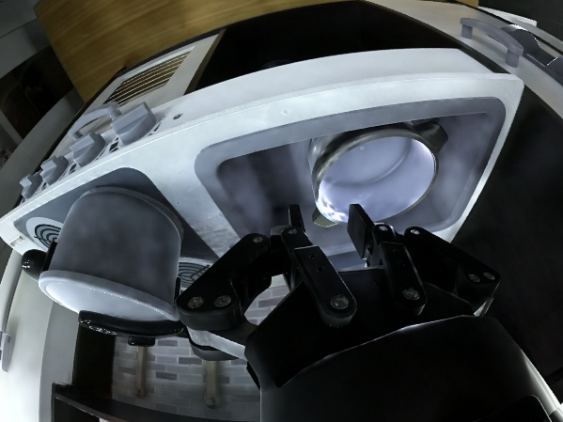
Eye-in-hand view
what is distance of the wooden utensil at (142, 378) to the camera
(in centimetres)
Around 30.1 centimetres
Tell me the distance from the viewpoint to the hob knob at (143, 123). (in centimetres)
Around 18.5 centimetres
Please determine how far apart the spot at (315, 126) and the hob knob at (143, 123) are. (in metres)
Around 0.144 metres
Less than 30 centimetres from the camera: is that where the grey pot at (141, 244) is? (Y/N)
Y
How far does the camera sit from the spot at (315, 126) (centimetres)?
Around 15.0 centimetres
